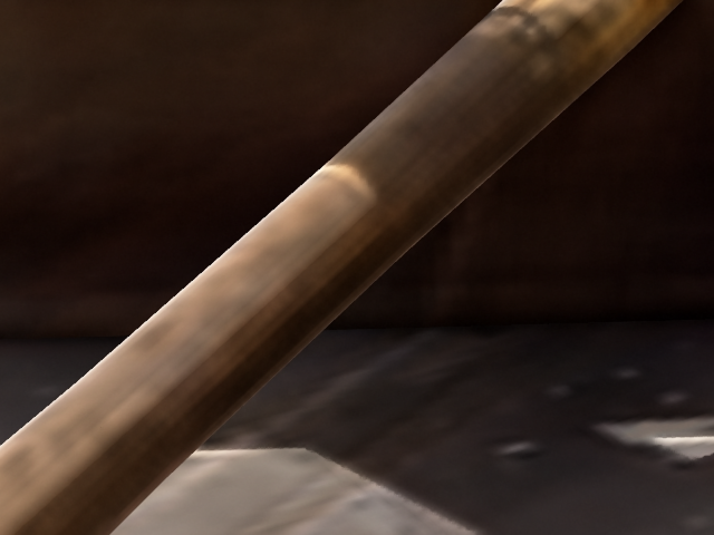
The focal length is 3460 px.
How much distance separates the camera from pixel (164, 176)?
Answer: Estimated at 68.3 cm.
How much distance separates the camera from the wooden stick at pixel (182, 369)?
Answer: Estimated at 58.6 cm.
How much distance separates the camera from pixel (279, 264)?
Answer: Estimated at 60.0 cm.
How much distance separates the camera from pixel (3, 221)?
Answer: Estimated at 68.6 cm.
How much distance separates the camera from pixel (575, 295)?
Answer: Estimated at 69.7 cm.
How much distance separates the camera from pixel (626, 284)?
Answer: Estimated at 69.6 cm.
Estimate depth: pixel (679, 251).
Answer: It's roughly 69.3 cm from the lens.
